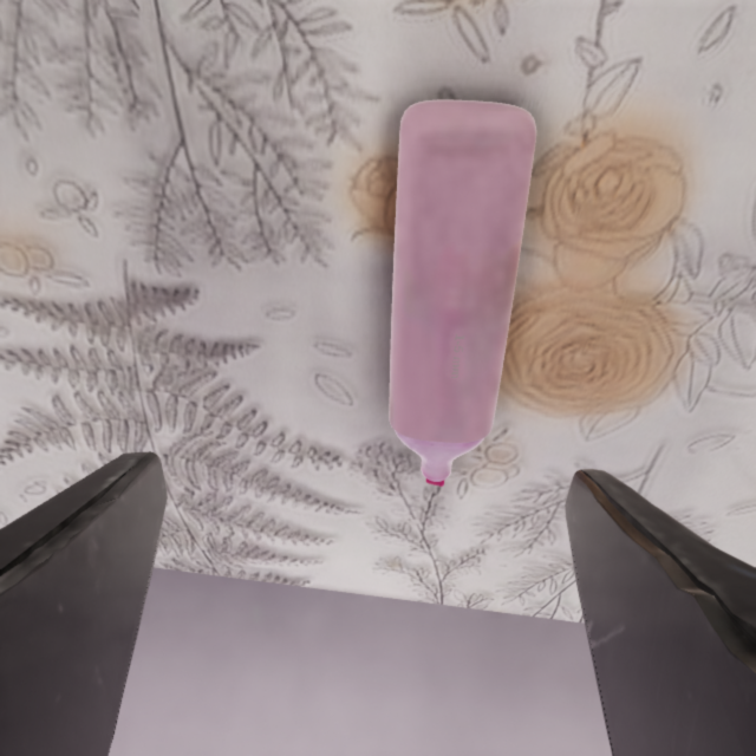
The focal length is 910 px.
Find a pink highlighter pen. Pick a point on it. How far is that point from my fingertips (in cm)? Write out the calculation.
Where the fingertips would meet: at (364, 450), depth: about 14.3 cm
Pink highlighter pen: at (458, 343), depth: about 17.8 cm
Forward = object depth - fingertip depth = 17.8 - 14.3 = 3.5 cm
Right of the fingertips: about 1.8 cm
Down from the fingertips: about -1.8 cm
Straight-line distance = sqrt(forward^2 + right^2 + down^2) = sqrt(3.5^2 + 1.8^2 + (-1.8)^2) = 4.3 cm
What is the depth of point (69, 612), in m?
0.109
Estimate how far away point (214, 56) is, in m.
0.153
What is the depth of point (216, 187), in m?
0.173
